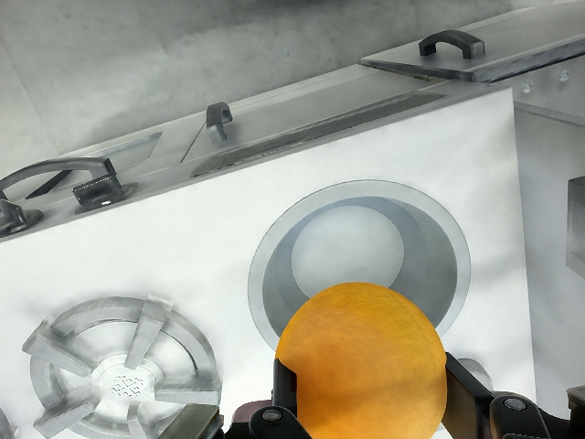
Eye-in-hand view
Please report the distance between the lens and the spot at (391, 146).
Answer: About 10.7 inches.
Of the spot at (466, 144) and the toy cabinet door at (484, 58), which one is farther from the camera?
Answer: Probably the toy cabinet door at (484, 58).
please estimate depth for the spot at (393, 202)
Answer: Estimated at 12.6 inches.
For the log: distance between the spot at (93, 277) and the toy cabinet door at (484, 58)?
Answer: Best guess: 13.9 inches.
